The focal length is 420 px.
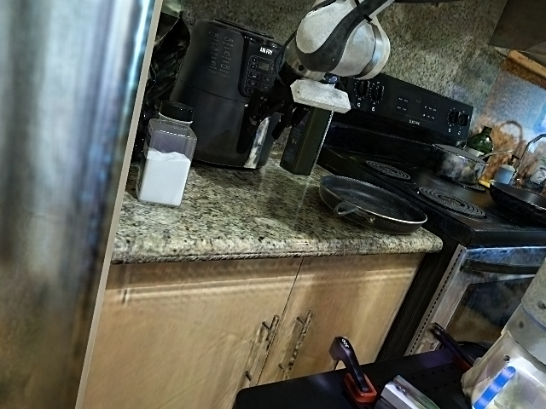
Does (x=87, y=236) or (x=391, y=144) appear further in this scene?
(x=391, y=144)

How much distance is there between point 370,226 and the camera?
3.061 ft

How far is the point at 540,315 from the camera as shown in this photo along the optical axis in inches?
19.01

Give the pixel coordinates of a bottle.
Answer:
(164, 144)

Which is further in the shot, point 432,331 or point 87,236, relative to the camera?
point 432,331

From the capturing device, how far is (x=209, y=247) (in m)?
0.654

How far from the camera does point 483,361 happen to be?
55.0 cm

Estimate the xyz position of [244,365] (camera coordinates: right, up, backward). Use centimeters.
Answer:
(-6.0, -33.5, -88.4)

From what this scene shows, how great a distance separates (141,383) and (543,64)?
2262mm

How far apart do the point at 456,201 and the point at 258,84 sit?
2.230 feet

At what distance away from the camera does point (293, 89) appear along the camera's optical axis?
2.532 ft

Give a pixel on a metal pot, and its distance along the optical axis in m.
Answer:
(472, 171), 1.547 m

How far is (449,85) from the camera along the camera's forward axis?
1.745 meters

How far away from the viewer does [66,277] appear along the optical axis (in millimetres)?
383

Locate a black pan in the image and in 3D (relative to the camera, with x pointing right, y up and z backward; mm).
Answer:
[380,202], at (294, 6, -1154)

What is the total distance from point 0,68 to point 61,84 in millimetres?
39

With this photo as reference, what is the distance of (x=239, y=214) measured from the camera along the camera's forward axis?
0.792 meters

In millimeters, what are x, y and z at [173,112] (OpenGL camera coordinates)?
(-158, 146, -674)

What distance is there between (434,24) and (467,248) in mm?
945

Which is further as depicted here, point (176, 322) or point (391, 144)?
point (391, 144)
